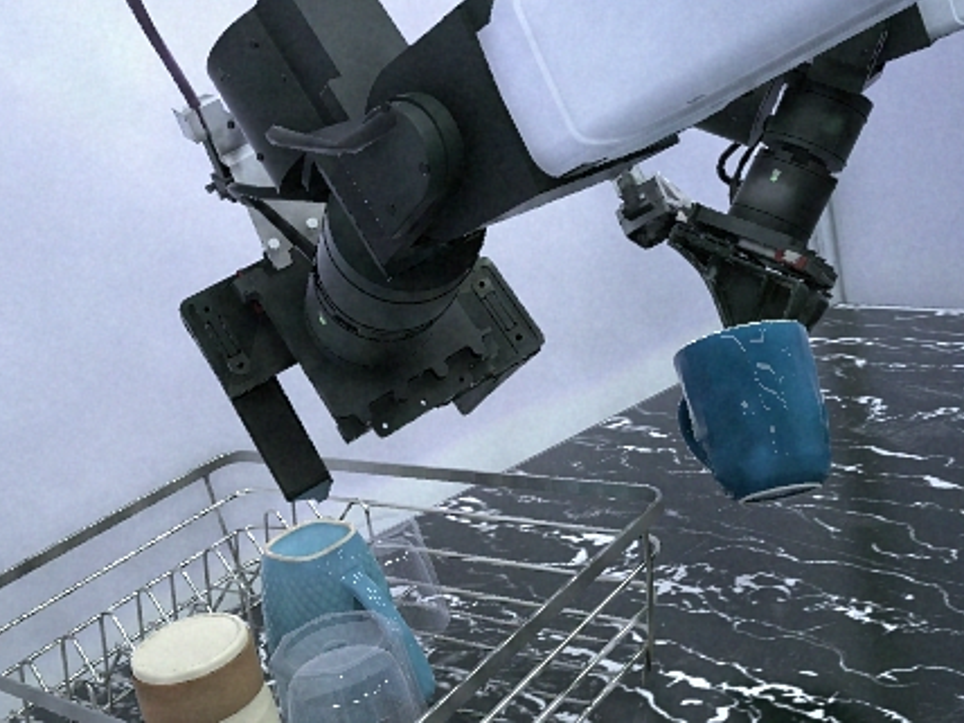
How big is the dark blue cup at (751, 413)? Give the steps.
Real size ~ 11.8 cm
Edge pixels: (730, 328), (773, 502)
Size in the image = sqrt((773 - 730)**2 + (502 - 328)**2) = 179 px
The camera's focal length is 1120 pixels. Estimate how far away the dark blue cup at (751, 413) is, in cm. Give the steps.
Depth = focal length * real size / size in the image = 1120 * 11.8 / 179 = 73.8 cm
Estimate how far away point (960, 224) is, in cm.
123.5
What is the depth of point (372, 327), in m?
0.425
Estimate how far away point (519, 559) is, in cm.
87.5
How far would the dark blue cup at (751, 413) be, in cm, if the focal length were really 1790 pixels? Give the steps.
Depth = focal length * real size / size in the image = 1790 * 11.8 / 179 = 118.0 cm
